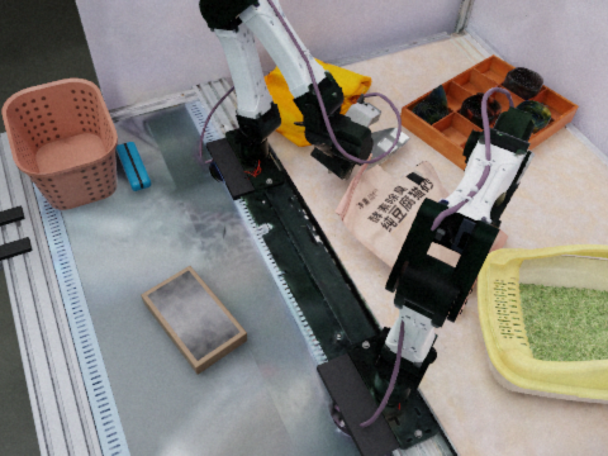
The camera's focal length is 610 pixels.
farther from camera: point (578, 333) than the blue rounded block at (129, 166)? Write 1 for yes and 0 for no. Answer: 0
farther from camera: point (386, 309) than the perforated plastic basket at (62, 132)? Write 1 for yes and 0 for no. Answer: 0
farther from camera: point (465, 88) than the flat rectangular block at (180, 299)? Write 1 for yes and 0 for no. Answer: 1
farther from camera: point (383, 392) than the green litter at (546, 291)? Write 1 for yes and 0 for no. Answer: 0
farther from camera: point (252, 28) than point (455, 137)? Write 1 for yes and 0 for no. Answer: 0
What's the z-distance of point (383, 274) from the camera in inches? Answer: Estimated at 47.9 in.
